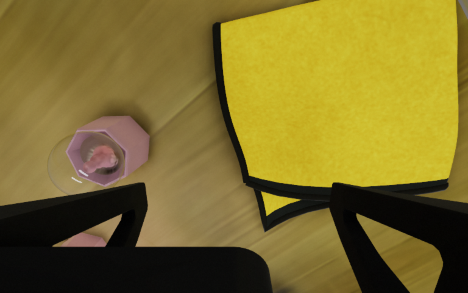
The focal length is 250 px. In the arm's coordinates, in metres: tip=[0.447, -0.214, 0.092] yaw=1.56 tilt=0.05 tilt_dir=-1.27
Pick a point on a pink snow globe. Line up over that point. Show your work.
Pink snow globe: at (92, 151)
Going straight down, the gripper lands at: (241, 146)
Offset right in the picture: about -0.087 m
Offset up in the picture: about 0.010 m (as if seen from straight overhead; perspective puts the point's pixel below the landing spot)
Picture right, in the arm's axes = (cos(yaw), sin(yaw)) = (cos(1.56), sin(1.56)) = (0.011, 1.000)
Picture up, in the arm's axes = (-sin(yaw), cos(yaw)) = (-1.000, 0.011)
Move = offset right * picture right + offset up * picture up = -0.087 * (0.011, 1.000) + 0.010 * (-1.000, 0.011) = (-0.011, -0.087) m
Goal = tip + move = (0.447, -0.214) + (-0.011, -0.087) = (0.436, -0.301) m
Length of the move = sqrt((-0.011)^2 + (-0.087)^2) = 0.088 m
Lined up before the move (within 0.02 m)? 0.088 >= 0.02, so no
